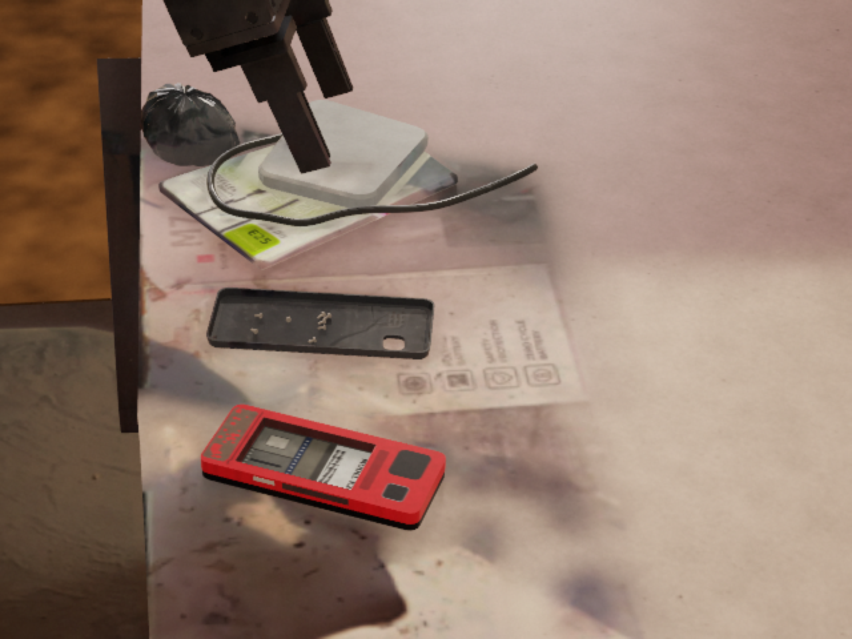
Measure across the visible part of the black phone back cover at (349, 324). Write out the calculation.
Actual size ~ 12.2 cm
Edge pixels: (210, 316), (432, 329)
Apparent size = sqrt((432 - 210)**2 + (329 - 316)**2) = 222 px
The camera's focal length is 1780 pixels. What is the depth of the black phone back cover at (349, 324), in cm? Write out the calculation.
Depth = focal length * actual size / apparent size = 1780 * 12.2 / 222 = 97.8 cm
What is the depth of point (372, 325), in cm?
97.0
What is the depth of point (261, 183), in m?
1.073
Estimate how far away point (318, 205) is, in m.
1.055
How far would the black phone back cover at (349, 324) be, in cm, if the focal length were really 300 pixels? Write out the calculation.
Depth = focal length * actual size / apparent size = 300 * 12.2 / 222 = 16.5 cm
